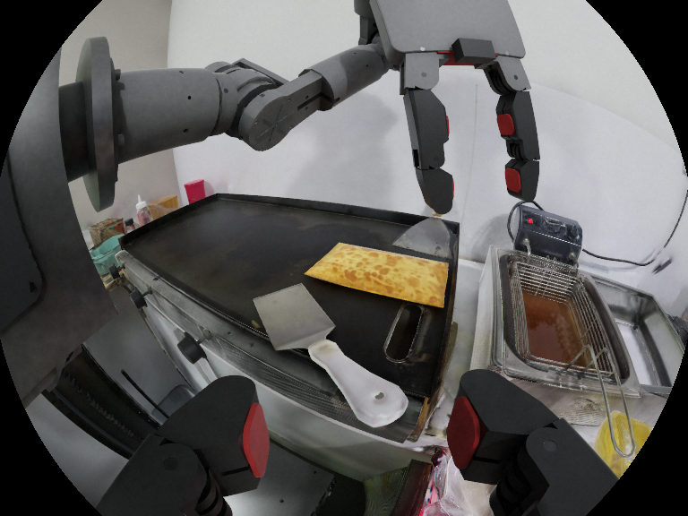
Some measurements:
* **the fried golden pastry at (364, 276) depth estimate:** 14 in.
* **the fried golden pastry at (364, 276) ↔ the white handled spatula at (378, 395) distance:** 9 in.
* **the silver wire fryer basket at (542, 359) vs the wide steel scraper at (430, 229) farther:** The wide steel scraper.
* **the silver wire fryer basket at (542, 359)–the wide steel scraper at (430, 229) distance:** 13 in.
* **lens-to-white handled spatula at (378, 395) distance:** 5 in.
